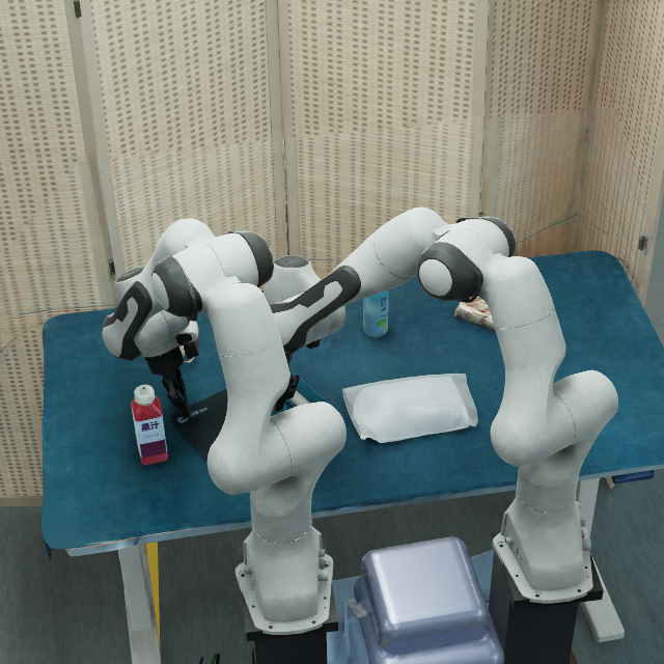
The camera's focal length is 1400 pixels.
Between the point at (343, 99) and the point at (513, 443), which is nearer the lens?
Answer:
The closer one is the point at (513, 443).
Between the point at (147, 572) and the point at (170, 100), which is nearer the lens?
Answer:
The closer one is the point at (170, 100).
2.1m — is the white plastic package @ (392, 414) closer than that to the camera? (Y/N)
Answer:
N
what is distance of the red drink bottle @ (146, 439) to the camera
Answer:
The red drink bottle @ (146, 439) sits about 2.86m away.
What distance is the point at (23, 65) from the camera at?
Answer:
2.89m or so.
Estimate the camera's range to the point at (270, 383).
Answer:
About 2.37m from the camera.
